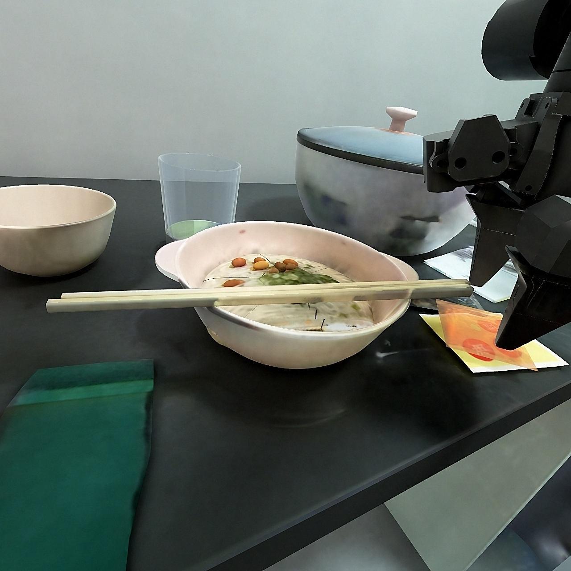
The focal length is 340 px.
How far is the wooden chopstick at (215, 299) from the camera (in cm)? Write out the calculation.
True size: about 23.9 cm
Edges: (46, 306), (473, 290)
Size in the image = sqrt((473 - 46)^2 + (306 - 290)^2) = 427 px
Depth = focal length * true size / size in the image = 340 * 23.9 / 427 = 19.0 cm
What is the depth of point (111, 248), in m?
0.334
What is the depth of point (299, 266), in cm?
27.2
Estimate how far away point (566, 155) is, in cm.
18.4
